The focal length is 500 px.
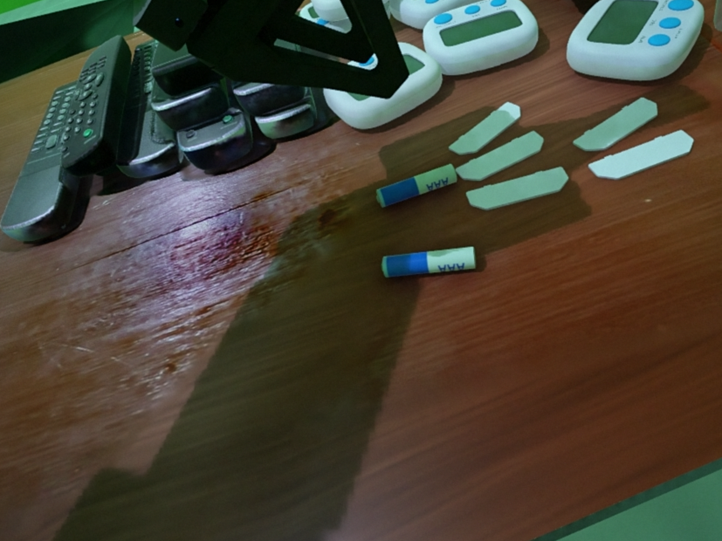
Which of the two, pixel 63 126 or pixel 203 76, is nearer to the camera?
pixel 203 76

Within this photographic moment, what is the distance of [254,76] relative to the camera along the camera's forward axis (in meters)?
0.178

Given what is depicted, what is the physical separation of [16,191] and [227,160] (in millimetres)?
159

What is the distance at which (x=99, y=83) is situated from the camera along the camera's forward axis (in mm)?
378

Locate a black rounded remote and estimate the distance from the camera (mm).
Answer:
(97,110), 355 mm

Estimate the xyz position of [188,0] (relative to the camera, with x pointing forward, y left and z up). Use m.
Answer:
(0.143, 0.050, 0.078)

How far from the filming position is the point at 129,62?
1.440 ft

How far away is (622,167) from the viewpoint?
0.249 metres

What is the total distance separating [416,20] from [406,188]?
185 millimetres

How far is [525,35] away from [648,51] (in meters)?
0.076

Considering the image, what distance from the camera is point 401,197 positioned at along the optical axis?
273mm

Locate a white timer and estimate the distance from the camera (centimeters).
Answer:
[467, 41], 32.9 centimeters

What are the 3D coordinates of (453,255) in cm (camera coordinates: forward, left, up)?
(23.2, -4.4, 0.7)

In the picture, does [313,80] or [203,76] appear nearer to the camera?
[313,80]

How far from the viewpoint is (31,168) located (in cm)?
37.3

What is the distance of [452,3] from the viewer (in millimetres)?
370

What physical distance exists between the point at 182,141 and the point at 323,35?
0.476 ft

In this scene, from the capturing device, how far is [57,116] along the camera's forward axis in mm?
417

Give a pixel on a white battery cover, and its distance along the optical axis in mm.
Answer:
[528,188], 257 mm

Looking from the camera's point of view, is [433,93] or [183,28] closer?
[183,28]
